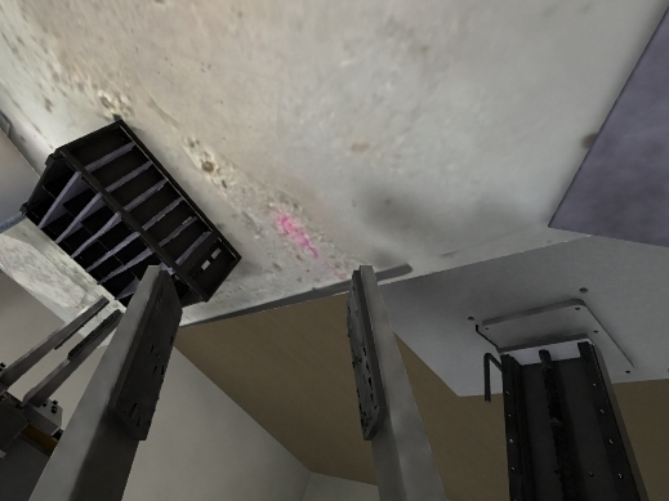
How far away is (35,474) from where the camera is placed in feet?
0.608

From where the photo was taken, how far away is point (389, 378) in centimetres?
8.4

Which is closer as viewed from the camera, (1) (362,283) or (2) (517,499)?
(1) (362,283)

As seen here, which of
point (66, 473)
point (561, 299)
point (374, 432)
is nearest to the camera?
point (66, 473)

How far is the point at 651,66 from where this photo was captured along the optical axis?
127 mm

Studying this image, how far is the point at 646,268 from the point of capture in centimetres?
55.2

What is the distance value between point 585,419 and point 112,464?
0.661 m

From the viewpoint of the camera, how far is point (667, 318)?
0.597m

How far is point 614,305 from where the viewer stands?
60.8 centimetres

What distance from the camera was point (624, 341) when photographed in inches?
25.53

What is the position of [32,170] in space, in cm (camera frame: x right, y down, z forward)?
(-28.1, -7.5, 26.3)

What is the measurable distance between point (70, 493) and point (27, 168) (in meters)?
0.330

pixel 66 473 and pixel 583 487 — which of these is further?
pixel 583 487

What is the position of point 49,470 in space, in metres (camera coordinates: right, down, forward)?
(-0.058, 0.044, 0.060)

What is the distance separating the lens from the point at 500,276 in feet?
2.070

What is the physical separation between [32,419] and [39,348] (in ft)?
0.142

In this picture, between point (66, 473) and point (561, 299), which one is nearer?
point (66, 473)

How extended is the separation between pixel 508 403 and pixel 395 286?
0.269 meters

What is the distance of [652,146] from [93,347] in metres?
0.320

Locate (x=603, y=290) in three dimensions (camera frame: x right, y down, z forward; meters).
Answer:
(0.412, 0.059, 0.595)

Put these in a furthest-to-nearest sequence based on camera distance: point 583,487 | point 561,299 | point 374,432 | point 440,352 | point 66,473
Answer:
point 440,352 → point 561,299 → point 583,487 → point 374,432 → point 66,473

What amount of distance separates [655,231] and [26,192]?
428 millimetres

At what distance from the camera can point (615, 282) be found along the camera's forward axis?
0.580m
